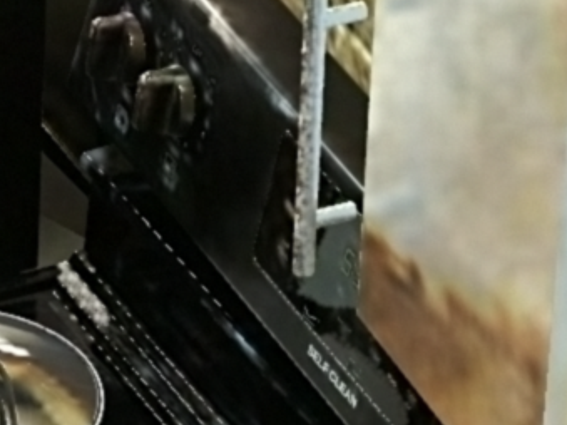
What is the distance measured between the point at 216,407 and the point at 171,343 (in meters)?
0.070

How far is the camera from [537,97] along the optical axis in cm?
237.3

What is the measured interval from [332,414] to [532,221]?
0.884 m

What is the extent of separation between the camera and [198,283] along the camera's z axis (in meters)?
3.393

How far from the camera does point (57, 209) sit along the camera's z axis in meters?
3.721

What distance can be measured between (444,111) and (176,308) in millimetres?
995

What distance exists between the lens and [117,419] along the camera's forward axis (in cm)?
342.8

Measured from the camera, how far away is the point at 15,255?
3.591m

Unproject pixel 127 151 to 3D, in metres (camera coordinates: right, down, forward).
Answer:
(-0.105, -0.041, 3.415)

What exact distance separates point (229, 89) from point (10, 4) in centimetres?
24.1

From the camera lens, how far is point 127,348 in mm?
3481

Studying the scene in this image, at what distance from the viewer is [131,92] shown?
3.406 m

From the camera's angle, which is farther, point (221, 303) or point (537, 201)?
point (221, 303)

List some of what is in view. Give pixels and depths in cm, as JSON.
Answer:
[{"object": "stove knob", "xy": [117, 52], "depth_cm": 337.9}]

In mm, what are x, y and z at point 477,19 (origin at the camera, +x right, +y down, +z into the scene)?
(92, -92, 2413)

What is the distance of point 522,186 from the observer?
7.907 ft
